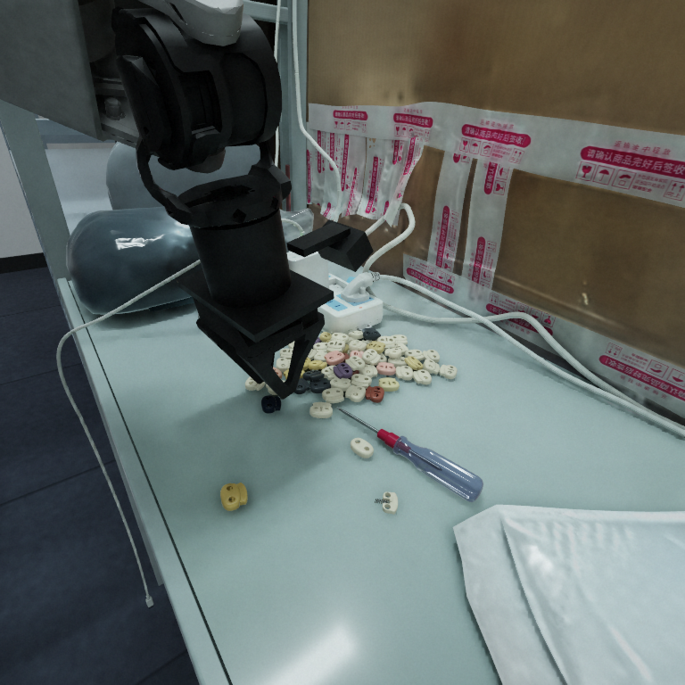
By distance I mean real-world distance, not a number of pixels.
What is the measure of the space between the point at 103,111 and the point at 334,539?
0.29 meters

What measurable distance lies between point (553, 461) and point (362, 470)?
15.2 cm

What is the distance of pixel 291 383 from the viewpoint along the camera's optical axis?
0.33 metres

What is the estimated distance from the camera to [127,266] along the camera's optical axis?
1.411 feet

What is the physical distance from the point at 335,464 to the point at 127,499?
1.10 m

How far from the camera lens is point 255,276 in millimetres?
253

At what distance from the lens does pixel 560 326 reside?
41.8 centimetres

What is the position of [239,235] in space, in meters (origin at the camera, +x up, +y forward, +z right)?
(0.062, 0.235, -0.060)

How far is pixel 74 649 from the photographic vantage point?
2.764 feet

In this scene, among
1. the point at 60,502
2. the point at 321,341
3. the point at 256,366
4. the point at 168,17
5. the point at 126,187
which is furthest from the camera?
the point at 60,502

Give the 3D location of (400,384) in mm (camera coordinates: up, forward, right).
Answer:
(-41, 391, 56)

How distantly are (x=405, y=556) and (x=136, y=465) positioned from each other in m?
0.20

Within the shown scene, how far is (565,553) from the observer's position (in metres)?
0.24

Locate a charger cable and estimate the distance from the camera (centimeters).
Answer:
(149,598), 70.0 centimeters

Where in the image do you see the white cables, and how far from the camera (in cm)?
[562, 350], 41.0 cm

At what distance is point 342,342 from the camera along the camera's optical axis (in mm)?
424

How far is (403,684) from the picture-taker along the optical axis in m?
0.19

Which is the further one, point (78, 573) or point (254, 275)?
point (78, 573)

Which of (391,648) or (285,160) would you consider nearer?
(391,648)
